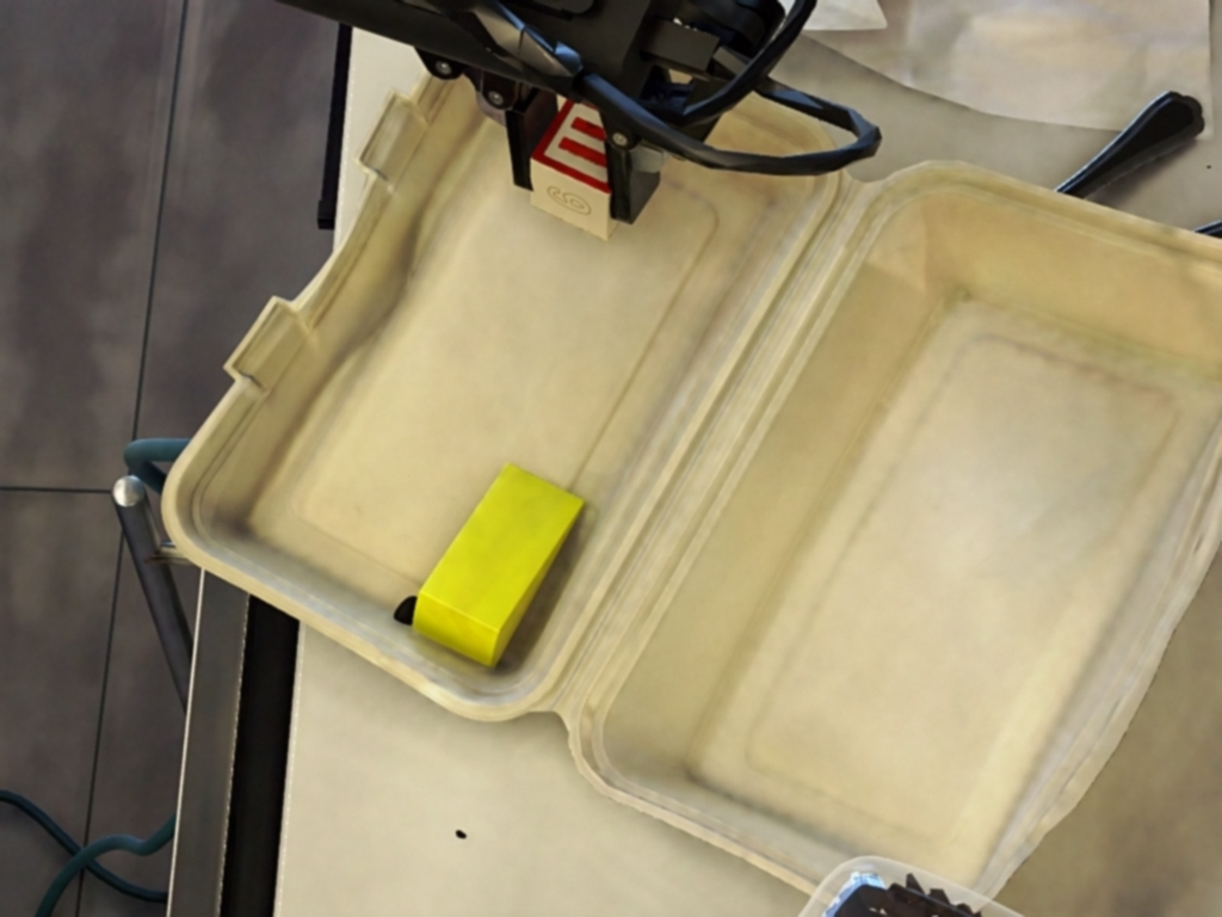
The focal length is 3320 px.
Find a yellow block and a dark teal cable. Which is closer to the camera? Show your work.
Yellow block: pixel (480, 585), depth: about 106.7 cm
Dark teal cable: pixel (137, 849), depth: about 177.9 cm
Depths: 106.7 < 177.9
Closer: yellow block
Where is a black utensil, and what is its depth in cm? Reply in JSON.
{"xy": [1149, 131], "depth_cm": 117.0}
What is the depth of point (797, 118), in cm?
110.0
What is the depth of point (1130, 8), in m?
1.195
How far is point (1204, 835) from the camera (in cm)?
105.9
